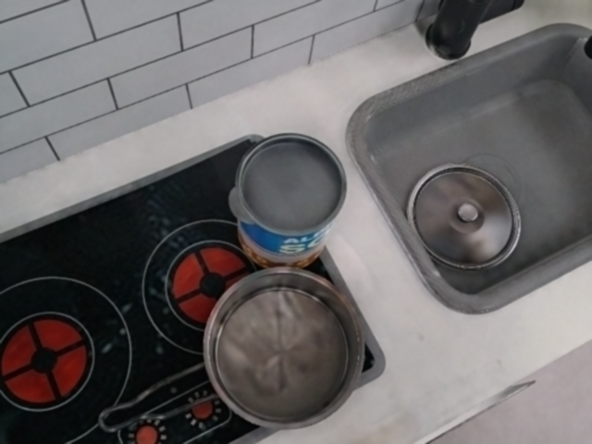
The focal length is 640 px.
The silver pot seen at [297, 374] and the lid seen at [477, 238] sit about 0.205m from each other.
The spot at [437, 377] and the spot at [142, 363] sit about 0.191m from each other.
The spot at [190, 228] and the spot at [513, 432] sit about 0.853m from each other.
